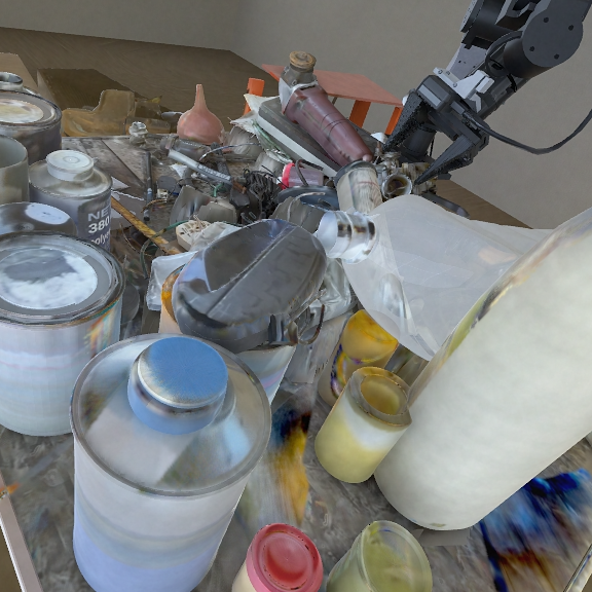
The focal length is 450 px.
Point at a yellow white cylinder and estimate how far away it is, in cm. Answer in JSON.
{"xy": [358, 421], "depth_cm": 33.5}
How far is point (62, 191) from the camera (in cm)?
45.1
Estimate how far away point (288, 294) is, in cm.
30.6
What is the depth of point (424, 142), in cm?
105.1
